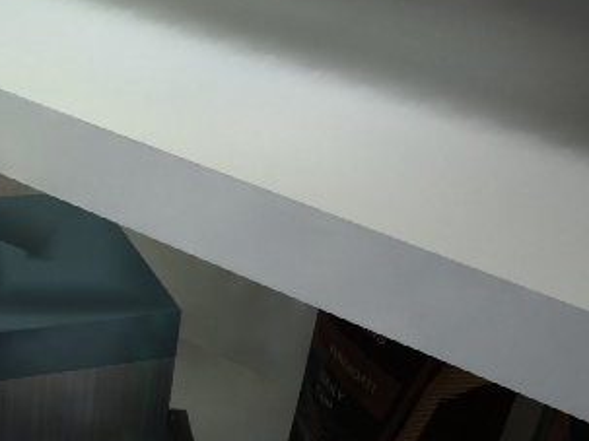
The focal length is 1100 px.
The estimated depth of point [337, 185] from the camera is eight inches.
The camera is separated from point [348, 41] by eleven inches.
Point [395, 269] is at a depth of eight inches.
